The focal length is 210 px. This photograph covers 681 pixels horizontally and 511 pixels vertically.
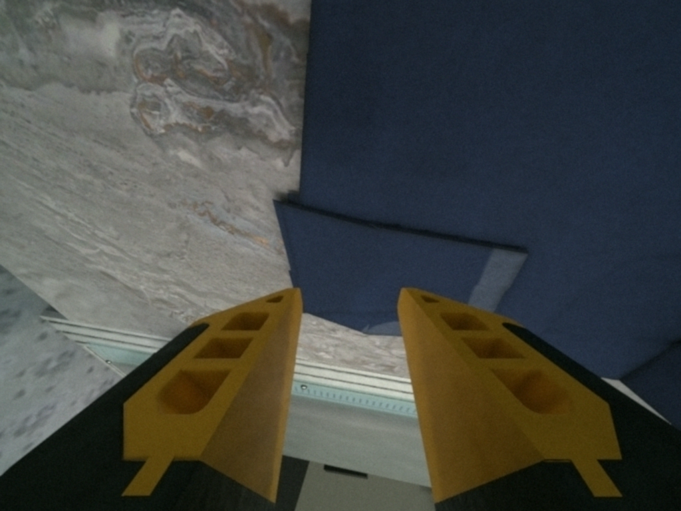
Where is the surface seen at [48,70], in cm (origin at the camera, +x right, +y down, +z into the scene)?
(-17.1, -10.9, 12.3)

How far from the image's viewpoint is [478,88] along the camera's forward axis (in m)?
0.097

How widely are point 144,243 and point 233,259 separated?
0.088 meters

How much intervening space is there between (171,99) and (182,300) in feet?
0.688

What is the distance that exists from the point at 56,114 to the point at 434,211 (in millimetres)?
255

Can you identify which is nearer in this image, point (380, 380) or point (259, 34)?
point (259, 34)

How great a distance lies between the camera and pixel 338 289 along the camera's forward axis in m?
0.183

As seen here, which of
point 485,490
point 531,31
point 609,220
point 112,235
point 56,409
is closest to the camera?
point 485,490

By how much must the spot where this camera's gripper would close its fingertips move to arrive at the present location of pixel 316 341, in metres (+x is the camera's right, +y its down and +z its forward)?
(-0.033, 0.087, 0.165)

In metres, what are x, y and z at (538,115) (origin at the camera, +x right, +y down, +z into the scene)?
(0.093, -0.066, 0.099)

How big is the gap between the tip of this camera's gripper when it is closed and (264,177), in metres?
0.104

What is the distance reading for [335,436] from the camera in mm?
482

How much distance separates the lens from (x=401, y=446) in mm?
451

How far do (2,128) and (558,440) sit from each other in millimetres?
322

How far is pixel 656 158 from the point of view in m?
0.102

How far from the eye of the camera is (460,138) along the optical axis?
109 millimetres

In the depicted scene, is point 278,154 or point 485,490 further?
point 278,154

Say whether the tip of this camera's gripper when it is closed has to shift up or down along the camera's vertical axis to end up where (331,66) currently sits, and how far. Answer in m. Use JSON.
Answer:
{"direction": "up", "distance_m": 0.108}

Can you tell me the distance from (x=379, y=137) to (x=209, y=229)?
152 mm

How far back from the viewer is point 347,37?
93mm

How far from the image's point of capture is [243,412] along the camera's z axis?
0.138ft

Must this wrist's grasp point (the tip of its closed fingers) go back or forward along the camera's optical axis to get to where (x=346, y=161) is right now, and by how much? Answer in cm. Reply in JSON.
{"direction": "forward", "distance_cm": 3.1}

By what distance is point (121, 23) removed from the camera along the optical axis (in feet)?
0.347

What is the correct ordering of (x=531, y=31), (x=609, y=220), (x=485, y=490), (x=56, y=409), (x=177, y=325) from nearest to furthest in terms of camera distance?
(x=485, y=490) < (x=531, y=31) < (x=609, y=220) < (x=177, y=325) < (x=56, y=409)

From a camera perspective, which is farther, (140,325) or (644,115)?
(140,325)

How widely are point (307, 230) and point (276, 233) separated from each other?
3.3 cm

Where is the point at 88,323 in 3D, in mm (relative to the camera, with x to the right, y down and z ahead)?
(-392, 106, 327)
